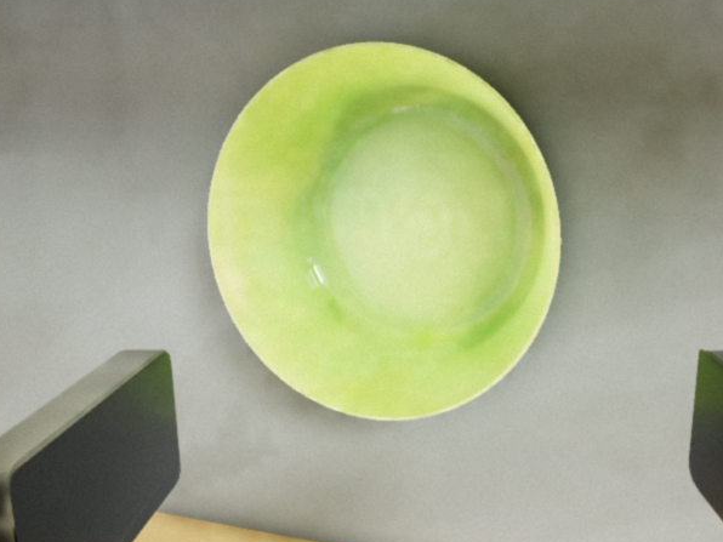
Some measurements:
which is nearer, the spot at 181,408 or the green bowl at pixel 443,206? the green bowl at pixel 443,206
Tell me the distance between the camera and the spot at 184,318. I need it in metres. approximately 0.304 metres
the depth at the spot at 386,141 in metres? approximately 0.253 metres
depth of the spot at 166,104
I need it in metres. approximately 0.289 metres
